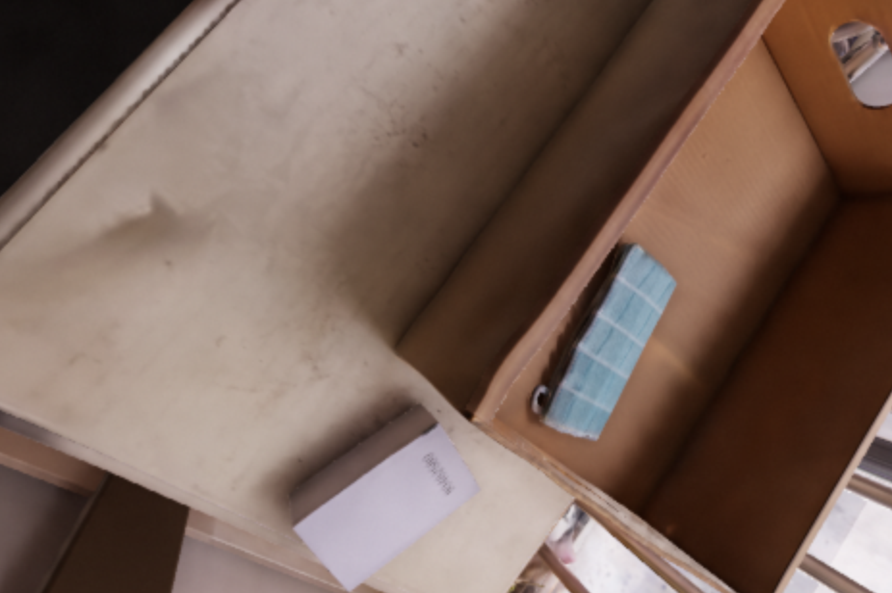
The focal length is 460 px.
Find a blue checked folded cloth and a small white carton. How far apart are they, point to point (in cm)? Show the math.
Blue checked folded cloth: at (613, 307), depth ~ 31.1 cm
Small white carton: at (403, 455), depth ~ 24.9 cm
Offset in the image plane ~ 15.6 cm
Depth offset = 31.1 - 24.9 = 6.2 cm
Straight-line distance = sqrt(offset in the image plane**2 + depth offset**2) = sqrt(15.6**2 + 6.2**2) = 16.8 cm
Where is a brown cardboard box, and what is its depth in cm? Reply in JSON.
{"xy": [844, 255], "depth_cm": 38.2}
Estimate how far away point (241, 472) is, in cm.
24.8
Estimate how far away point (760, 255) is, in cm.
38.4
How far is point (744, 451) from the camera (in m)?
0.348
